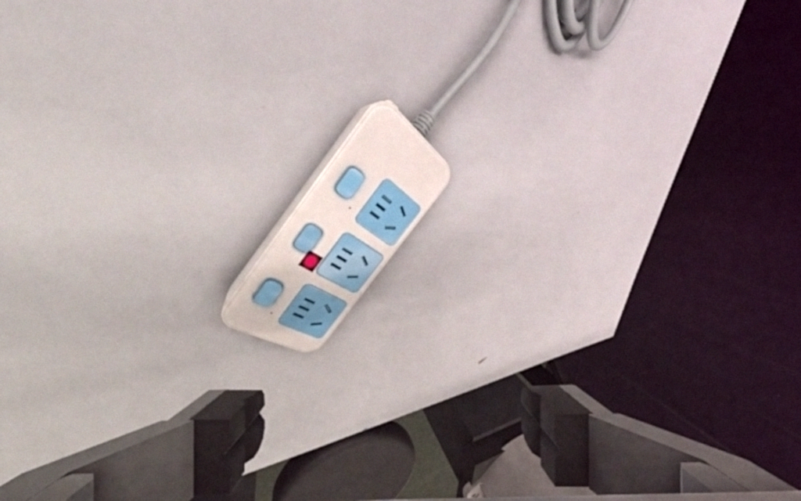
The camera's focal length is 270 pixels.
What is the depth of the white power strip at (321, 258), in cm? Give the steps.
Actual span ≈ 18.4 cm
Edges: (263, 338), (429, 111)
Span in the image = √((429 − 263)² + (338 − 111)²) = 281 px
Distance = focal length × actual span ÷ span in the image = 270 × 18.4 ÷ 281 = 17.7 cm
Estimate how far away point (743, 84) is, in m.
0.733
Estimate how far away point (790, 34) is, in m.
0.658
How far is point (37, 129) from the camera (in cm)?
12.9
